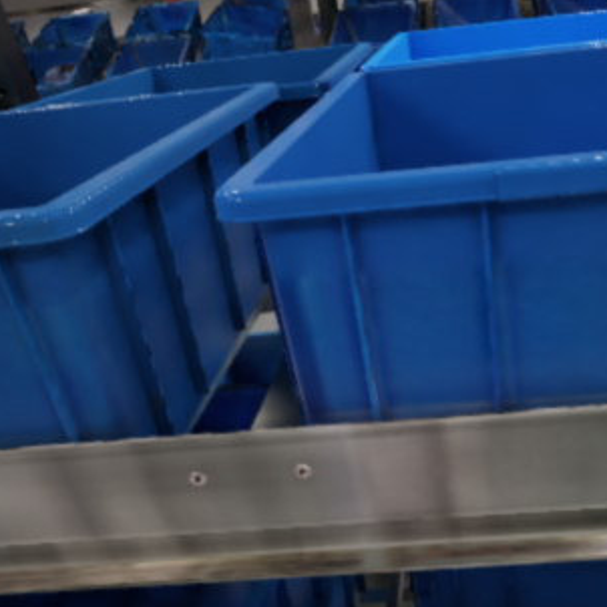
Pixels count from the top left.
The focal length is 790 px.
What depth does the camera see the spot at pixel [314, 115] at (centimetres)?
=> 56.5 cm.
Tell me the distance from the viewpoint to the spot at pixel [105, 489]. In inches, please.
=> 17.9 in.
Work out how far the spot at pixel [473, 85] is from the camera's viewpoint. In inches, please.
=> 30.4 in.
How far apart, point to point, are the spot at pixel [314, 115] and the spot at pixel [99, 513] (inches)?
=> 11.6 in.
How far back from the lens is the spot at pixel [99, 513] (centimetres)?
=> 46.5 cm.
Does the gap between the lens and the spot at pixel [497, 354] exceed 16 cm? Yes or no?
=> Yes.
